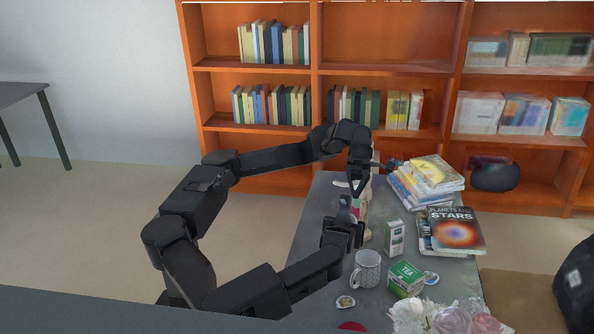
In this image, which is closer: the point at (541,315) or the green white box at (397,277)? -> the green white box at (397,277)
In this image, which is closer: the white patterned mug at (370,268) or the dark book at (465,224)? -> the white patterned mug
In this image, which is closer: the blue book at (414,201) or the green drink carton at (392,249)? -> the green drink carton
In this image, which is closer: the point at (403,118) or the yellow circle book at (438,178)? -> the yellow circle book at (438,178)
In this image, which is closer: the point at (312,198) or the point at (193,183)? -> the point at (193,183)
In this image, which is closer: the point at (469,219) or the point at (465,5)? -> the point at (469,219)
